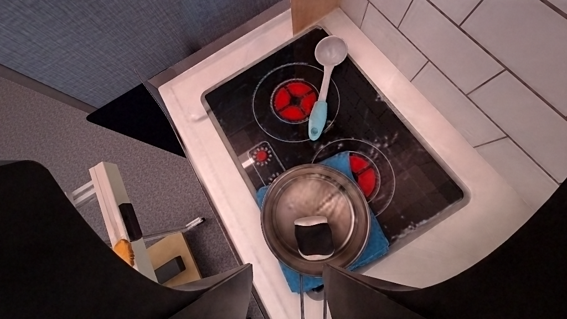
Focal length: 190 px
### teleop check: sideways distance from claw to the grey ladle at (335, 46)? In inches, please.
My estimate is 2.4 in to the right.

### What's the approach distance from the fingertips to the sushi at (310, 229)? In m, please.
That'd be 0.050 m.

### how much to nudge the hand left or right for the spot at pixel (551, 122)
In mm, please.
Should be 196 mm to the right.

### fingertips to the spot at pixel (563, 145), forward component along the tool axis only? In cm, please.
Something like 5.1 cm.

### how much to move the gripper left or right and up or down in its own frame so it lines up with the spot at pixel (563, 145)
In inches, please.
In the gripper's frame, pointing the fingers straight at the spot at pixel (563, 145) calls for a shift of 8.1 in to the right and 2.5 in up.

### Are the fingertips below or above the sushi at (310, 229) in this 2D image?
The fingertips appear below the sushi at (310, 229) in the 2D image.

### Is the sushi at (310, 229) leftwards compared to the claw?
no

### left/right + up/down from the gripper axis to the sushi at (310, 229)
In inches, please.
You'd move 0.8 in to the right and 0.5 in down.

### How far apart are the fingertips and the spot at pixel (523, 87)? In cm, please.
Estimated at 21.8 cm.

